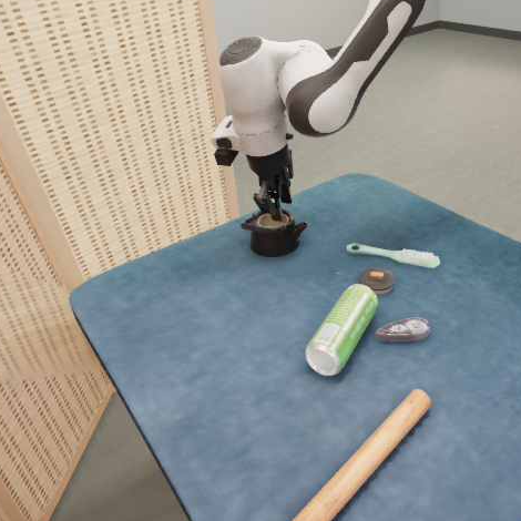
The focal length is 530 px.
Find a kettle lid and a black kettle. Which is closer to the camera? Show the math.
Kettle lid: pixel (380, 279), depth ≈ 87.5 cm
Black kettle: pixel (266, 235), depth ≈ 96.7 cm
Compare the depths: 87.5 < 96.7
Closer: kettle lid
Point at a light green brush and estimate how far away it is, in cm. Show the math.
Pixel: (428, 263)
Edges: (345, 247), (439, 261)
Size in pixels = √((439 − 345)² + (261 − 247)²) = 95 px
Physical size ≈ 16.6 cm
Depth = focal length × physical size ÷ size in pixels = 530 × 16.6 ÷ 95 = 92.6 cm
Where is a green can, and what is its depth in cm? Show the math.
Pixel: (346, 310)
Edges: (325, 318), (358, 340)
Size in pixels = √((358 − 325)² + (340 − 318)²) = 40 px
Physical size ≈ 5.3 cm
Depth = focal length × physical size ÷ size in pixels = 530 × 5.3 ÷ 40 = 70.2 cm
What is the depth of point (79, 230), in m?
1.404
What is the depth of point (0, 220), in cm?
117.5
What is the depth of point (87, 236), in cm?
142.8
